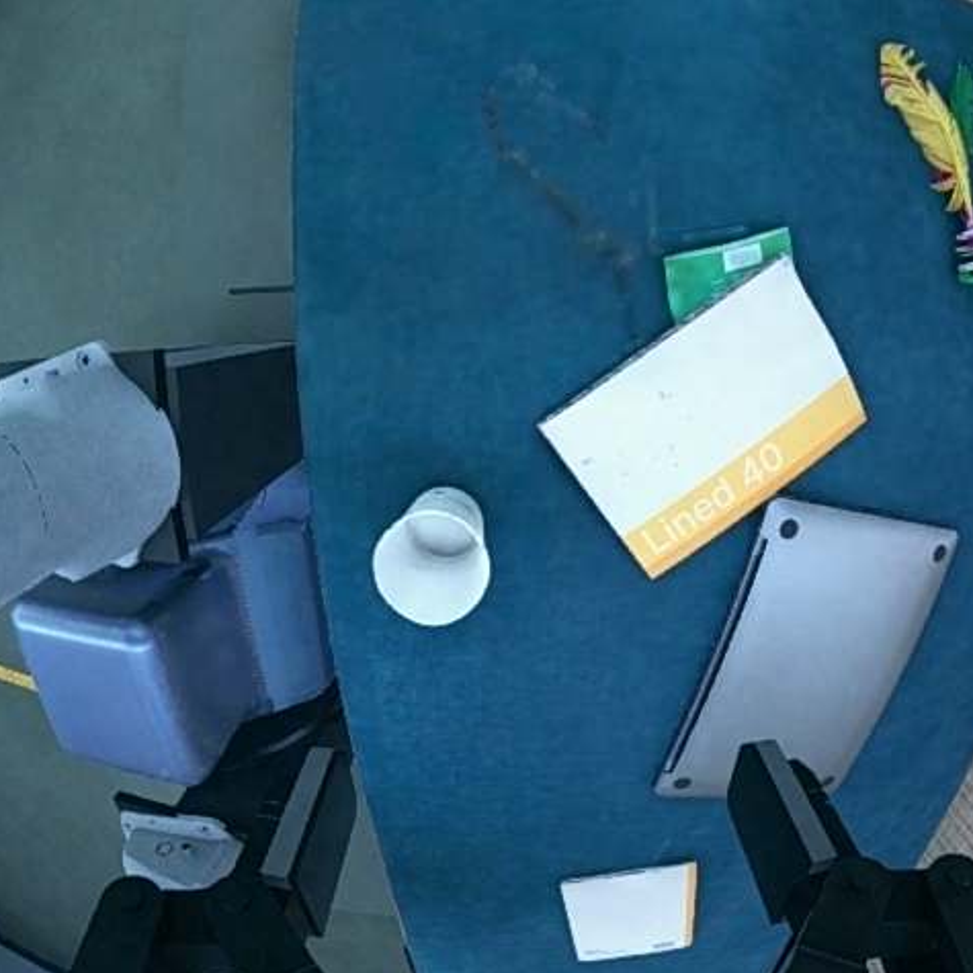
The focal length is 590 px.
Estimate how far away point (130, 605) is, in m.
0.443
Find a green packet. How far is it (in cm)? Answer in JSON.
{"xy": [720, 265], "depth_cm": 37.1}
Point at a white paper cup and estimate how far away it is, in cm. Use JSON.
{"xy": [433, 588], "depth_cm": 37.7}
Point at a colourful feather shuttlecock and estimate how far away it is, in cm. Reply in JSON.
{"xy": [935, 125], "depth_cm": 34.4}
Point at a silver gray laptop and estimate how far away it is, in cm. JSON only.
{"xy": [814, 627], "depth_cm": 42.0}
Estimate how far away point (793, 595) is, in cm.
41.4
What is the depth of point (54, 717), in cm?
43.5
